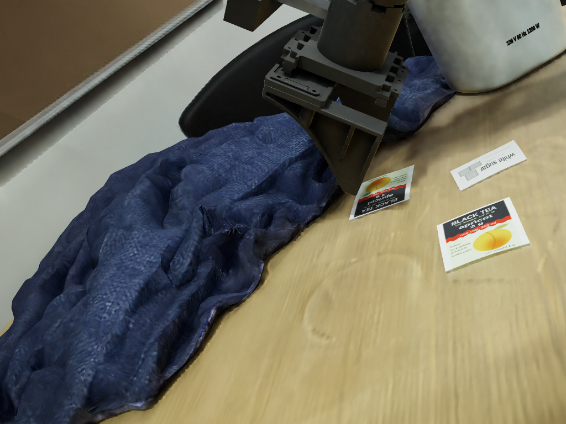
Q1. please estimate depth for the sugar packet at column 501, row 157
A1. approx. 50.1 centimetres

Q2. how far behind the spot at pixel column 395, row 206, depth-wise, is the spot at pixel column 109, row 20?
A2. approx. 74.8 centimetres

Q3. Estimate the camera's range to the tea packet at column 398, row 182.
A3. approx. 56.4 centimetres

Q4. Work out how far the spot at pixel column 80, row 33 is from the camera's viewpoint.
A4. approx. 118.6 centimetres

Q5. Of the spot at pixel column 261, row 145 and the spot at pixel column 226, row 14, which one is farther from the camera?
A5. the spot at pixel column 261, row 145

